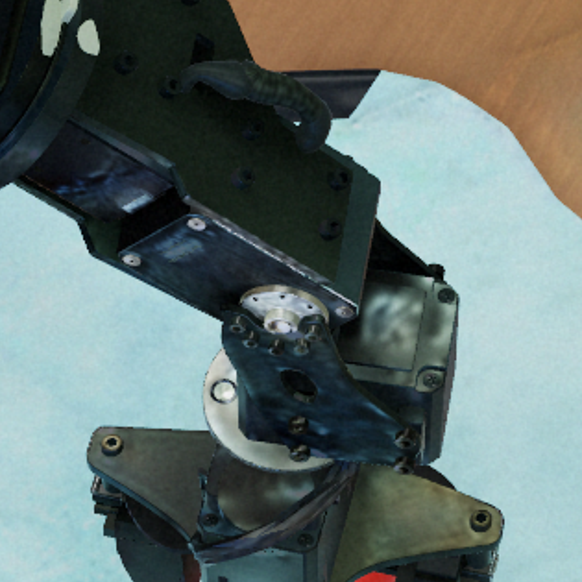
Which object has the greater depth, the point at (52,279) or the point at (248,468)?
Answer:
The point at (52,279)
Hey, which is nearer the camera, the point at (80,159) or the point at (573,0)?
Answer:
The point at (80,159)
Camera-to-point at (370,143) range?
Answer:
About 103.8 centimetres
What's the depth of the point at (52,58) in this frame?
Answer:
About 72.7 centimetres
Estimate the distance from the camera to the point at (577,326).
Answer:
About 100.6 centimetres
